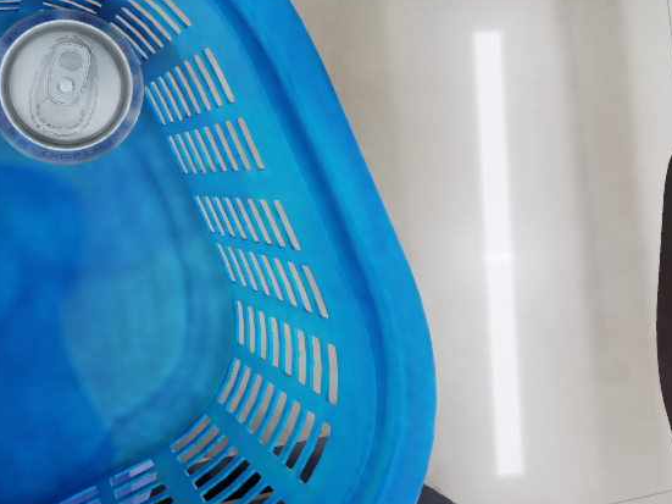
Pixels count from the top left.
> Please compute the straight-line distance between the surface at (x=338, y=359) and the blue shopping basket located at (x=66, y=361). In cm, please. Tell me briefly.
About 22.0 centimetres apart.
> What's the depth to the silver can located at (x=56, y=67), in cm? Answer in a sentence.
That's 53.5 centimetres.
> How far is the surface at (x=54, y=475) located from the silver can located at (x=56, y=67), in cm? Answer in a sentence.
I get 26.2 centimetres.
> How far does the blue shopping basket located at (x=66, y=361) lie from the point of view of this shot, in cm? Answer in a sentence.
I'd estimate 70.4 centimetres.
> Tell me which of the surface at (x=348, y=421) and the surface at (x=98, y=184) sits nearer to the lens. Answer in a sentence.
The nearer one is the surface at (x=348, y=421).
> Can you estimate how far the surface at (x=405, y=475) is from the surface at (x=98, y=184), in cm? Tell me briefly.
approx 28.4 centimetres
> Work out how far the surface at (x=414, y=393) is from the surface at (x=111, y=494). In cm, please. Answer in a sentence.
The distance is about 23.9 centimetres.
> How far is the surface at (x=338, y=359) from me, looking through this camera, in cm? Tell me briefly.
Depth: 53.9 centimetres.
